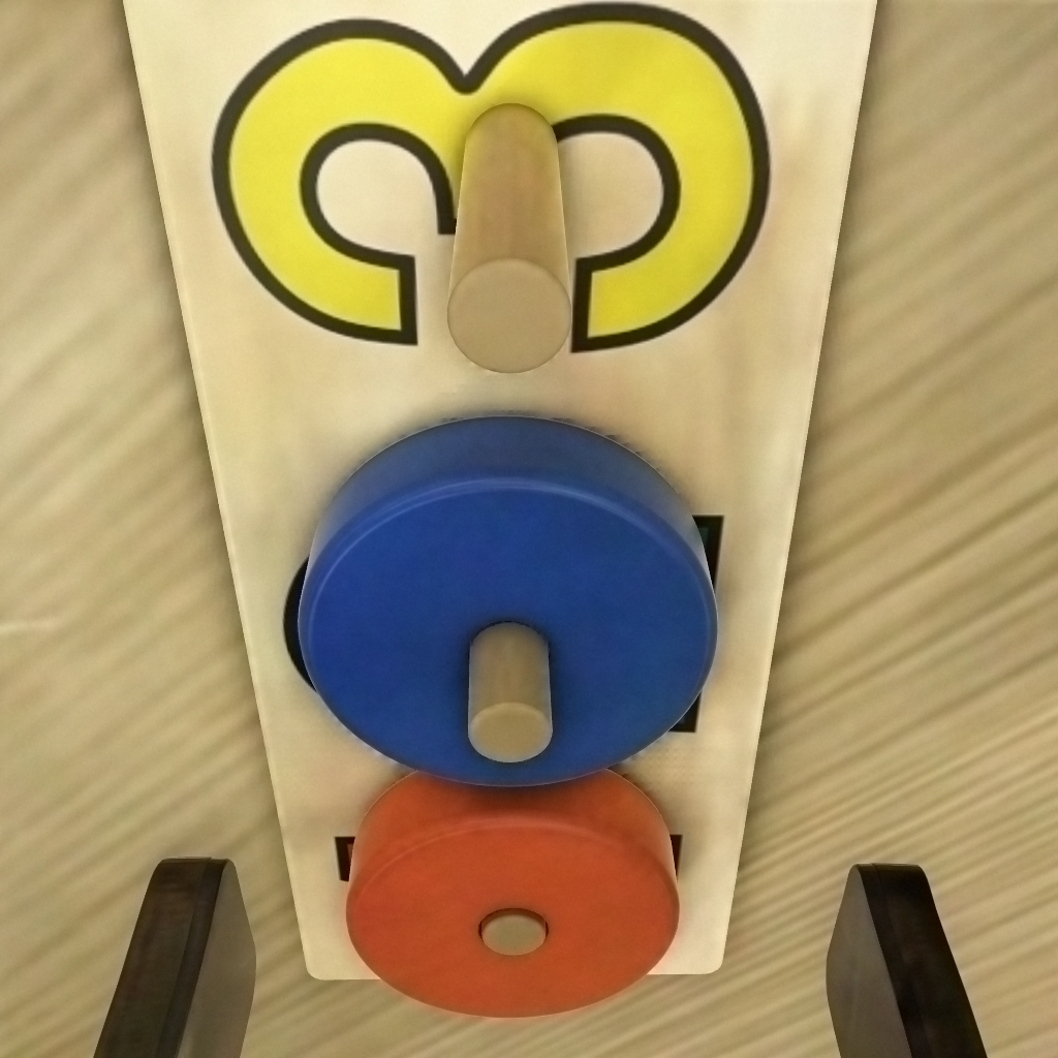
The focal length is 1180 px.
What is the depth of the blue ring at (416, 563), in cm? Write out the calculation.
Physical size ≈ 3.6 cm
Edge pixels: (299, 600), (716, 600)
Size in pixels = 716 − 299 = 417 px
Distance from the camera = focal length × physical size ÷ size in pixels = 1180 × 3.6 ÷ 417 = 10.2 cm
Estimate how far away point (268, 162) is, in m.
0.089
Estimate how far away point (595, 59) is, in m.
0.085
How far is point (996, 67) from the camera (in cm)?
9.8
